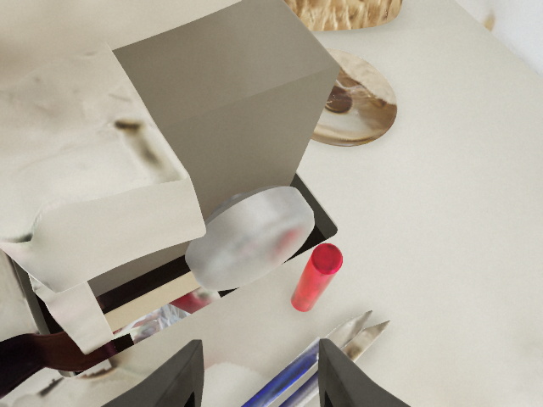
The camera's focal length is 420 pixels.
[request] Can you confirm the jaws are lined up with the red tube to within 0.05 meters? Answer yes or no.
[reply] yes
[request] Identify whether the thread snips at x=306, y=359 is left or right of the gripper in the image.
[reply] right
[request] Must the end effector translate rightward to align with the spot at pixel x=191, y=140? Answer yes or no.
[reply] no
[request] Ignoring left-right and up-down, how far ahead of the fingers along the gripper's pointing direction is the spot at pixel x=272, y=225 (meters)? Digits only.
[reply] 0.047
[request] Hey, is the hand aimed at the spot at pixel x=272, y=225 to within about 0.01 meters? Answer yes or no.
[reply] no
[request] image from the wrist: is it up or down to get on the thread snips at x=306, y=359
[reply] down
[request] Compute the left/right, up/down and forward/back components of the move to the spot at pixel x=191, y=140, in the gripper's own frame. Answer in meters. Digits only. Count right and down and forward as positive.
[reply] [-0.027, -0.054, 0.055]
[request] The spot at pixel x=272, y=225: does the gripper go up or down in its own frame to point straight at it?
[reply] up
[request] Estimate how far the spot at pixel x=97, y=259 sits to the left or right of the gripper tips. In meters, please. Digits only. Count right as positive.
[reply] -0.048
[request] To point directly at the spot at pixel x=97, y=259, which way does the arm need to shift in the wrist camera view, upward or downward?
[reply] up
